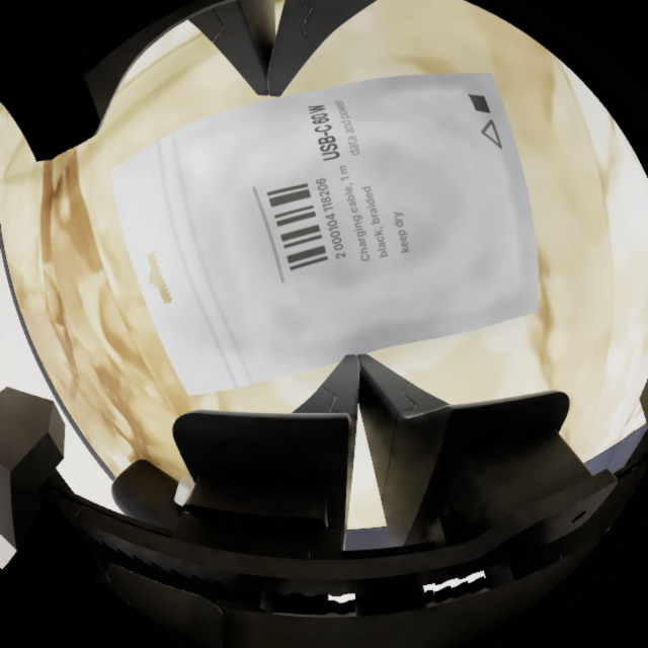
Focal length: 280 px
<question>Between the grey cable packet near <282, 252> and the point at <244, 597>, which is nearer the lens? Tell me briefly.</question>
<answer>It's the point at <244, 597>.</answer>
<question>The point at <365, 86> is how far from the camera (cm)? Round it. Tell me briefly.</question>
<answer>It's about 7 centimeters away.</answer>
<question>Range to the point at <172, 284> (cm)? Round it. Tell me briefly.</question>
<answer>Its depth is about 10 centimeters.</answer>
<question>Could you tell me how far apart the grey cable packet near <282, 252> and the point at <480, 243> really are (cm)? Round it. Tell me briefly.</question>
<answer>Roughly 7 centimeters.</answer>
<question>For the point at <212, 369> and the point at <480, 243>, whose distance to the camera is larger? Tell me briefly.</question>
<answer>My answer is the point at <212, 369>.</answer>
